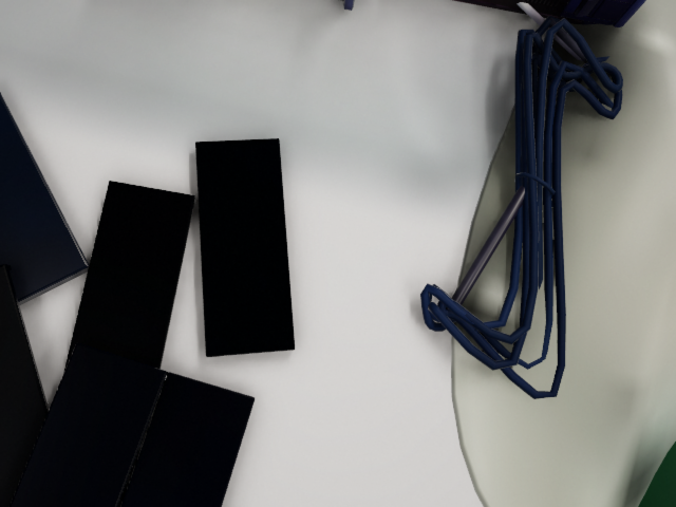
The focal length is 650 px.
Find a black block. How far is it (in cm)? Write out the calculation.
Pixel: (77, 418)
Edge pixels: (43, 422), (136, 456)
Apparent size = sqrt((136 - 43)^2 + (456 - 422)^2) = 99 px
Real size ≈ 2.9 cm
Depth = focal length * real size / apparent size = 650 * 2.9 / 99 = 19.0 cm
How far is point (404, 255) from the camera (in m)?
0.228
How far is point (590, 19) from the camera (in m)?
0.244
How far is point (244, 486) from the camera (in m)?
0.207
